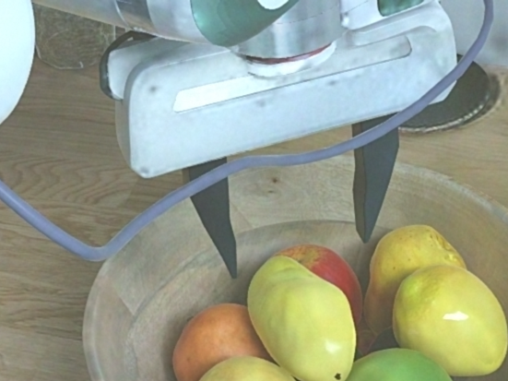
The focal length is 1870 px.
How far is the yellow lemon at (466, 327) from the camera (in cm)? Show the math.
True span ≈ 8.1 cm
Endpoints: (398, 289), (506, 350)
Span in the image = √((506 - 398)² + (350 - 289)²) = 124 px
Distance from the camera = focal length × true span / span in the image = 1870 × 8.1 / 124 = 122.2 cm
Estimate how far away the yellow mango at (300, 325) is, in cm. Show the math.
True span ≈ 6.2 cm
Endpoints: (277, 362), (328, 282)
Span in the image = √((328 - 277)² + (362 - 282)²) = 95 px
Distance from the camera = focal length × true span / span in the image = 1870 × 6.2 / 95 = 122.0 cm
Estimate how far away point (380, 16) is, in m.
1.038
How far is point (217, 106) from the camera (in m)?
1.066
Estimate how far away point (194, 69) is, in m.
1.044
